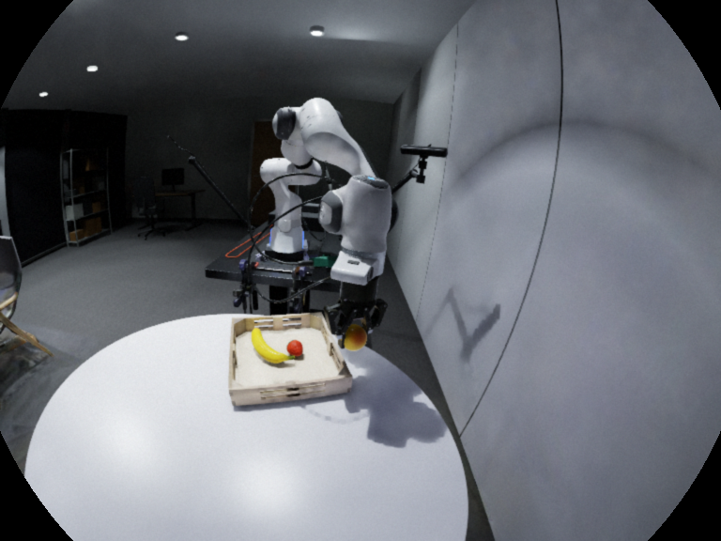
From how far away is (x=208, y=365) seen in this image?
1.991ft

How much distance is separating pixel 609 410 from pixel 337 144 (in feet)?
3.238

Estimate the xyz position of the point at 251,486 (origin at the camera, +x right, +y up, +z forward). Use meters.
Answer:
(-0.191, -0.376, 0.343)

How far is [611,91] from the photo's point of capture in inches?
16.51

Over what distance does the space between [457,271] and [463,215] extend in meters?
0.346

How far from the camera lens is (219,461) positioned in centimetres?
37.1

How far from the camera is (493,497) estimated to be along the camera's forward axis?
0.782m

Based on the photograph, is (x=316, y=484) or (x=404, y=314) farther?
(x=404, y=314)

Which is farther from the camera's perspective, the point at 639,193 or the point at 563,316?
the point at 563,316

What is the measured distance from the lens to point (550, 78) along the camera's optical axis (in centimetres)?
67.5

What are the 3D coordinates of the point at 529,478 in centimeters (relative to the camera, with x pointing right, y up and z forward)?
(60.4, -74.5, 63.7)

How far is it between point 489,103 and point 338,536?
5.791ft

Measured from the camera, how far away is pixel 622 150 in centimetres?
43.8

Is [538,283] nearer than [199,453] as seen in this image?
No

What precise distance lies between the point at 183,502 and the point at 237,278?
837 mm

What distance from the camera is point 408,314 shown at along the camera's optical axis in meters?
2.521

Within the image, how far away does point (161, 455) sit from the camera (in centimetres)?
33.6
